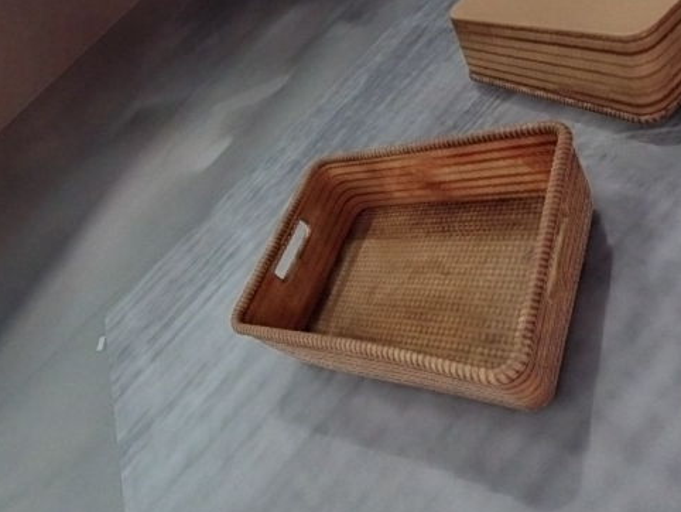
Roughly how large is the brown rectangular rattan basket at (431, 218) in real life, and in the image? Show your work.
Actual size: about 30.0 cm
Edge pixels: (387, 381), (438, 138)
Size in pixels = sqrt((438 - 387)^2 + (381 - 138)^2) = 248 px
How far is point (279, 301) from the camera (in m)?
0.645
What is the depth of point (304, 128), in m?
1.101
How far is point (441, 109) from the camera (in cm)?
83.9
